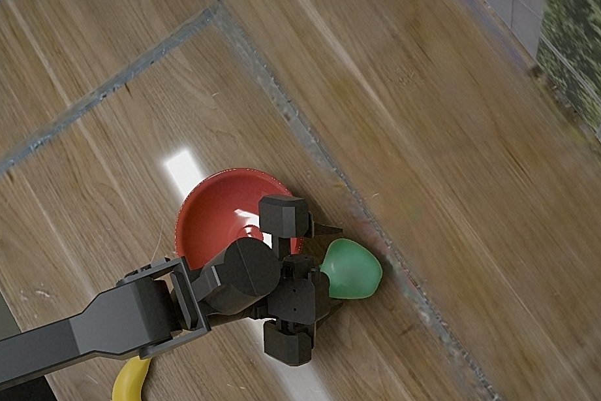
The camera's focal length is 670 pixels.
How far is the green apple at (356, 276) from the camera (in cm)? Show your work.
Actual size ≈ 7.0 cm
Edge pixels: (324, 259), (377, 287)
Size in the image = sqrt((377 - 324)^2 + (287 - 259)^2) = 60 px
Depth = focal length * actual size / size in the image = 670 * 7.0 / 60 = 78.2 cm
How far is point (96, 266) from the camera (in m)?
0.895
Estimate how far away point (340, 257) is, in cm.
76.0
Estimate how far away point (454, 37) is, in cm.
82.9
